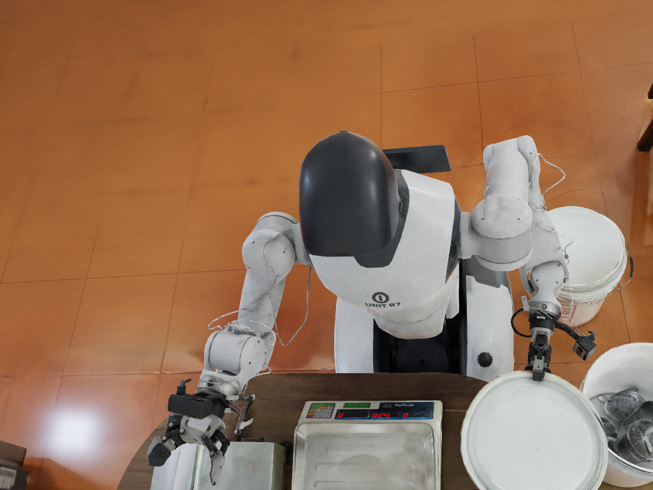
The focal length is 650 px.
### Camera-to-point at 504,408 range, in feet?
around 4.9 ft

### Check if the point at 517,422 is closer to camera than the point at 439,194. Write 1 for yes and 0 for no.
0

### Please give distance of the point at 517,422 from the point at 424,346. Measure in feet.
around 2.6 ft

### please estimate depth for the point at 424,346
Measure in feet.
around 7.4 ft

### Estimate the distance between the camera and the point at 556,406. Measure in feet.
around 4.8 ft

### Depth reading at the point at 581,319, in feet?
around 7.8 ft

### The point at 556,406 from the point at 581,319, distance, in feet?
around 3.3 ft

